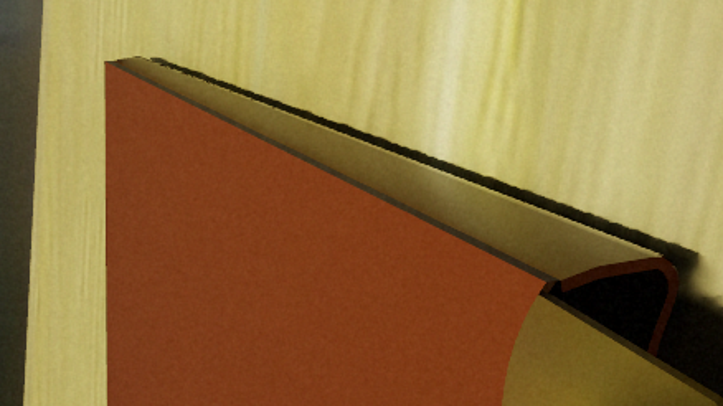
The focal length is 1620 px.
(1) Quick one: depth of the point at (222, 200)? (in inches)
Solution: 12.3 in.
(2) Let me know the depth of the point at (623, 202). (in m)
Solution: 0.220 m.
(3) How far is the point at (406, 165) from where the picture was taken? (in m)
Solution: 0.259 m.
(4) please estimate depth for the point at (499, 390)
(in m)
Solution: 0.209 m.
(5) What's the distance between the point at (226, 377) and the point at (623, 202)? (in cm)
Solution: 11.9 cm.
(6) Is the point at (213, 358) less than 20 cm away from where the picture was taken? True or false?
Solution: False.
